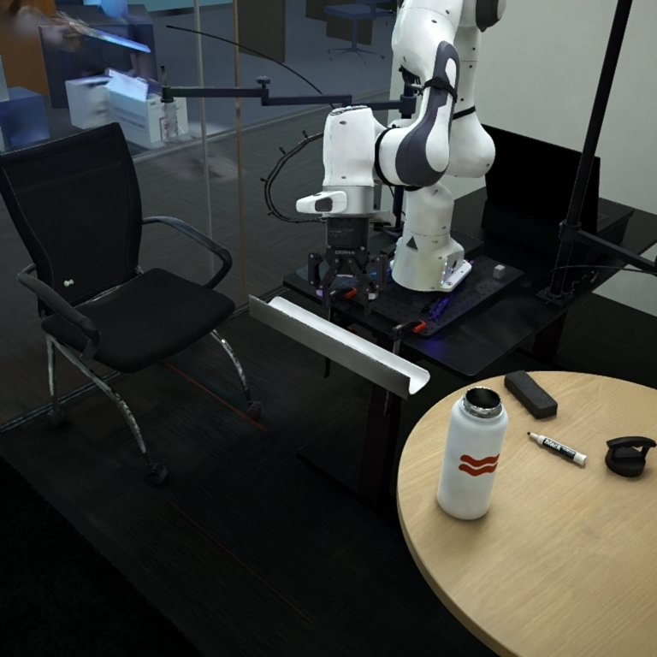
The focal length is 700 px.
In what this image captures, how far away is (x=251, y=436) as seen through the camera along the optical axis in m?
2.357

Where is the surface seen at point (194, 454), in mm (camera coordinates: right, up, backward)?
(-436, -411, -2274)

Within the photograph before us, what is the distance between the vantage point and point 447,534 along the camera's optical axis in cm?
116.1

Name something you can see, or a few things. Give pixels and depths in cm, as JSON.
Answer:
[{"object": "light grey trough", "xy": [287, 322], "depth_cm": 104.3}, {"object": "mesh back chair", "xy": [127, 310], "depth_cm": 222.4}, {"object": "black bottle lid", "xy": [624, 448], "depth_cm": 132.2}, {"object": "dark grey duster", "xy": [546, 406], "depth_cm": 140.7}, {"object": "white water bottle", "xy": [477, 442], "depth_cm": 109.2}, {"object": "white marker", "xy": [564, 449], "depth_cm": 132.0}]

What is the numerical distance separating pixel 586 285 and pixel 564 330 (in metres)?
1.162

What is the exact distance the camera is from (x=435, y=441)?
53.18 inches

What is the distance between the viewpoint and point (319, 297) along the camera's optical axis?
1.770m

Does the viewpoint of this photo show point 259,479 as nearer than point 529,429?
No

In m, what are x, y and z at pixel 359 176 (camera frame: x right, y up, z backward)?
(0.052, 0.253, -1.166)

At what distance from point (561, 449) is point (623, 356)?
1.708 meters

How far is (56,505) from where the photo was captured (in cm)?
207.4

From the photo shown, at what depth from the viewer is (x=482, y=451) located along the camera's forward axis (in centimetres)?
110.1

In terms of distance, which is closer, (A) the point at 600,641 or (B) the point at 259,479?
(A) the point at 600,641

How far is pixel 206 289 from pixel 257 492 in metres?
0.684

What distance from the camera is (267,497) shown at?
2.131m

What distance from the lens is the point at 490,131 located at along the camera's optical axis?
6.192 ft

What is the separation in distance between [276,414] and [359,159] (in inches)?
56.84

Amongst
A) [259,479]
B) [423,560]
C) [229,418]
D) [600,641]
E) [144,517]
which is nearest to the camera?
[600,641]
